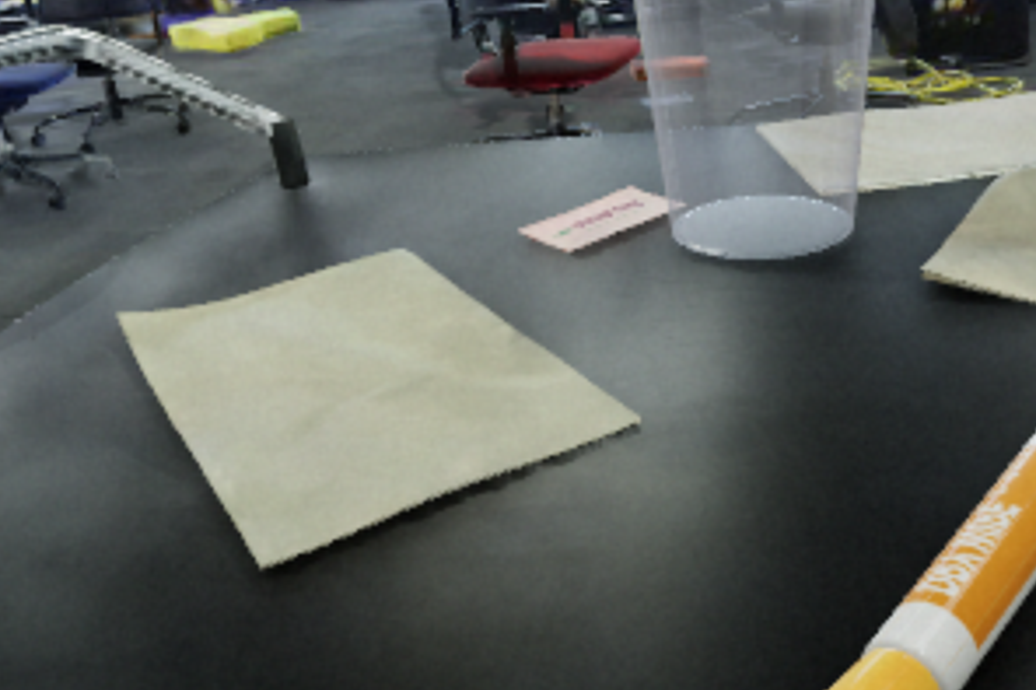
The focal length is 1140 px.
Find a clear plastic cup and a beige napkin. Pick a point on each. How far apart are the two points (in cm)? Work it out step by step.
Clear plastic cup: at (768, 12), depth ≈ 35.7 cm
Beige napkin: at (446, 390), depth ≈ 33.3 cm
Gap in the image plane ≈ 15.2 cm
Depth gap = 35.7 - 33.3 = 2.4 cm
Total distance = √(gap in the image plane² + depth gap²) = √(15.2² + 2.4²) = 15.4 cm
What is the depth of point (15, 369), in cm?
38.0
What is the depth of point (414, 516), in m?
0.278
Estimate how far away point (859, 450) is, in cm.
28.7
